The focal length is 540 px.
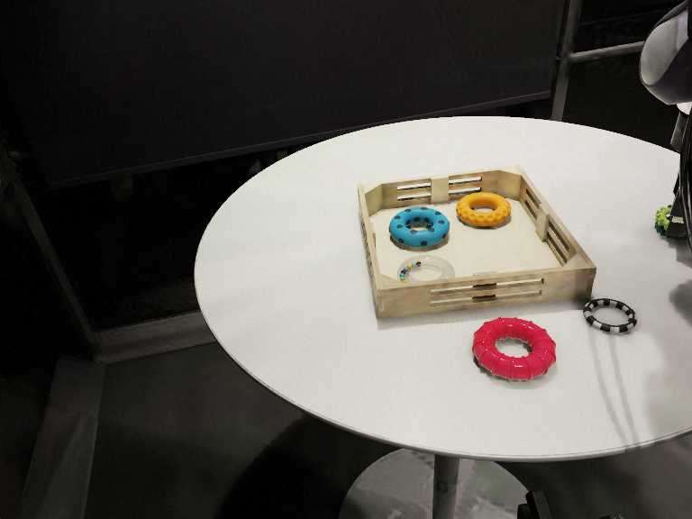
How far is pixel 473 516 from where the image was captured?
1.588m

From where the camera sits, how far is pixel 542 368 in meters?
0.636

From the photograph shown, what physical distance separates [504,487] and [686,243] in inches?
42.60

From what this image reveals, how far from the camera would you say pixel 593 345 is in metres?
0.685

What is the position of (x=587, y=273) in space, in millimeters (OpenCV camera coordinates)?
(310, 18, 725)

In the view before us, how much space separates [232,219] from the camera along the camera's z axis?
3.303 ft

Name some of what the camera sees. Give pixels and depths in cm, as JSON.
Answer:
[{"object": "red donut toy", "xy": [532, 336], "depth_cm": 67.3}, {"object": "orange donut toy", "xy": [462, 213], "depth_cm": 91.5}]

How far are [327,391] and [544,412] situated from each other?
9.57 inches

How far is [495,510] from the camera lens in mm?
1600

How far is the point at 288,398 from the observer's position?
0.650 m

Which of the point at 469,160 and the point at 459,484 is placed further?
the point at 459,484

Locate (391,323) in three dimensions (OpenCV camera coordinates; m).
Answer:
(0.061, 0.086, 0.744)

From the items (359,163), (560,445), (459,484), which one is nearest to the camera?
(560,445)

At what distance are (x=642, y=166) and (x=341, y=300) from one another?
63.8cm

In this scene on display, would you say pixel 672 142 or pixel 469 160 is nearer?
pixel 672 142

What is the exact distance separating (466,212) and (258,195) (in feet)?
1.344

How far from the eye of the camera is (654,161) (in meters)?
1.040

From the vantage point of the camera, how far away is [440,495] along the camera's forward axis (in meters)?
1.376
